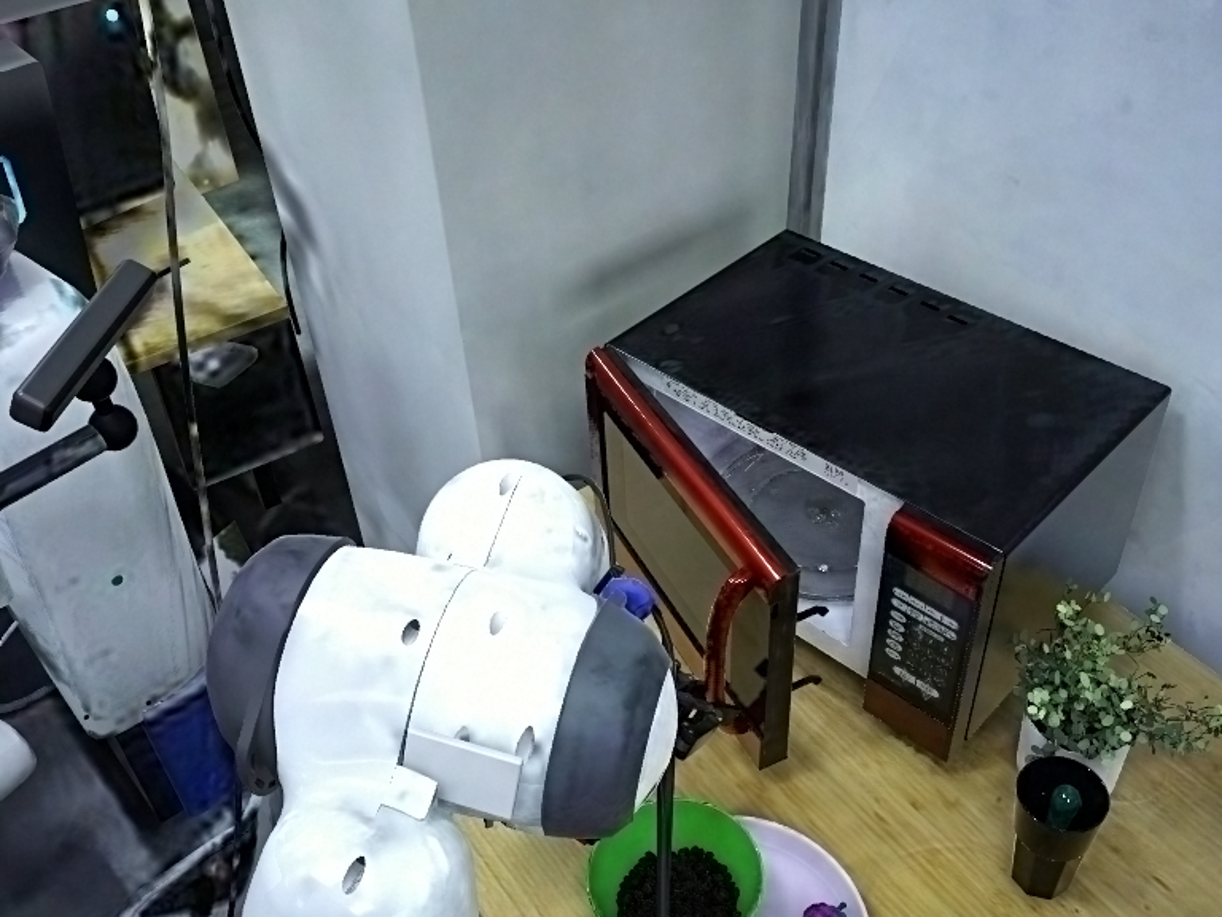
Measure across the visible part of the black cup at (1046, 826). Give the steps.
Real span ≈ 7.1 cm
Edge pixels: (1013, 824), (1097, 831)
Span in the image = sqrt((1097 - 1013)^2 + (831 - 824)^2) = 84 px
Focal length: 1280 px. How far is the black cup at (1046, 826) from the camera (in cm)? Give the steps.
Depth = focal length * real span / span in the image = 1280 * 7.1 / 84 = 108.2 cm
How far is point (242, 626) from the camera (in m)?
0.561
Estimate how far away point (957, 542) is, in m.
1.113
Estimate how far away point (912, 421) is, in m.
1.241
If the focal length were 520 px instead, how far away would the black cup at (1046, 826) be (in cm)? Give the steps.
Depth = focal length * real span / span in the image = 520 * 7.1 / 84 = 44.0 cm
